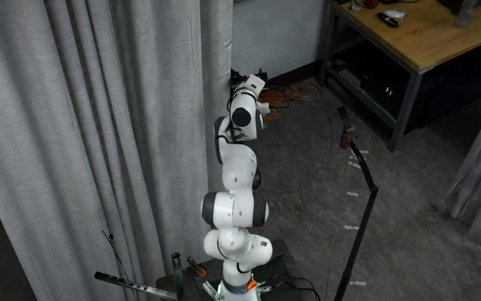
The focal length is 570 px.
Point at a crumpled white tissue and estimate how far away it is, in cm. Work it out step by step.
Pixel: (389, 13)
Edges: (385, 10), (403, 16)
Size in pixels = sqrt((403 - 385)^2 + (16 - 10)^2) = 19 px
True size: about 12.6 cm
Depth = focal length * true size / size in pixels = 570 * 12.6 / 19 = 378.0 cm
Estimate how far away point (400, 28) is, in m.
3.746
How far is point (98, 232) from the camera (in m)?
2.242
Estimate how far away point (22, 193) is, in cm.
201.5
